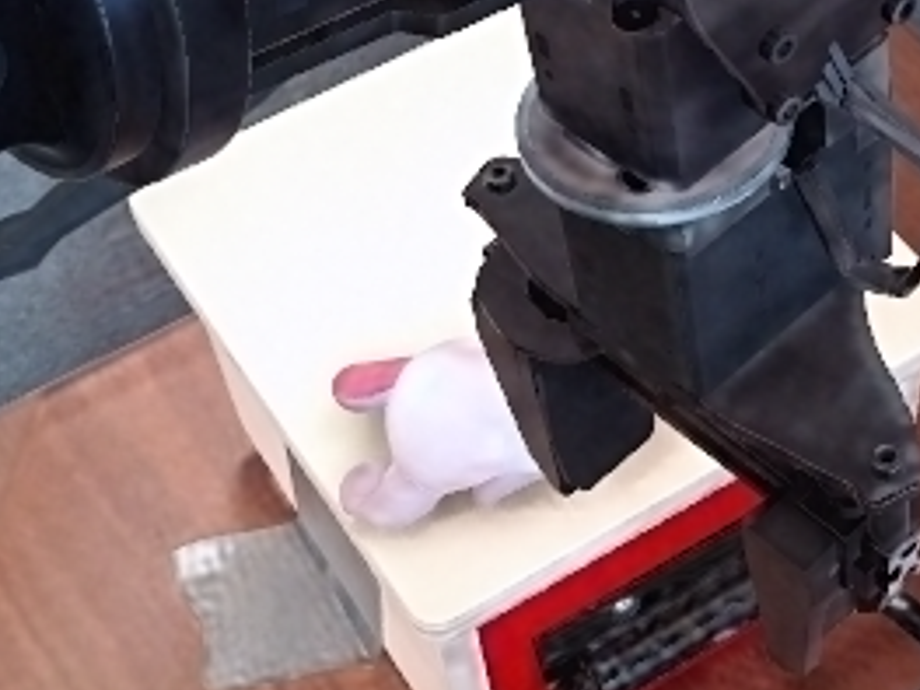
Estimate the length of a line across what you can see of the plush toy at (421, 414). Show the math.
True size ≈ 3.1 cm
Edges: (406, 357), (443, 497)
Size in pixels = √((443 − 406)² + (497 − 357)²) = 145 px
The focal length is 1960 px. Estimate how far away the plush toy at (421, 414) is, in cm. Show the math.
Distance = focal length × true size / size in pixels = 1960 × 3.1 / 145 = 41.9 cm
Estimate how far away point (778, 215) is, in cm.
29.3
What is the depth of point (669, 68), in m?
0.251
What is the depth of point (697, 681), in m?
0.522
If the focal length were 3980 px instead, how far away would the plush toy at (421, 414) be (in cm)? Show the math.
Distance = focal length × true size / size in pixels = 3980 × 3.1 / 145 = 85.1 cm
